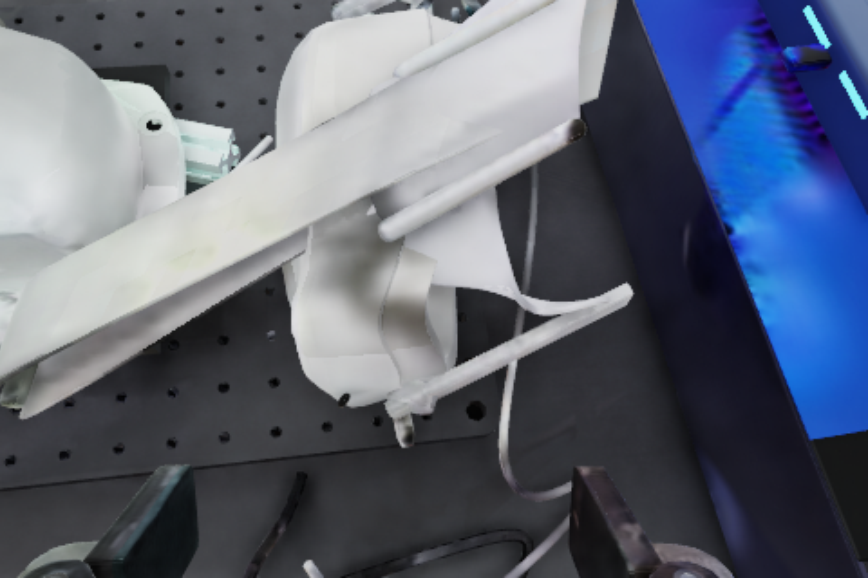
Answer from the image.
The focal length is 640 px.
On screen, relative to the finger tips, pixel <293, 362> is higher.
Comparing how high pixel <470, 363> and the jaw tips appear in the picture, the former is higher.
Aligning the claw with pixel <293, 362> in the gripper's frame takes 5.3 centimetres to the left and 2.9 centimetres down.
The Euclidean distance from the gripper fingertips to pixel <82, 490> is 22.5 centimetres.
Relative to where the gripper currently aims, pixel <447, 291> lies 2.7 centimetres to the right and 0.8 centimetres up.
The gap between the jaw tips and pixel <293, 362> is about 18.1 centimetres.
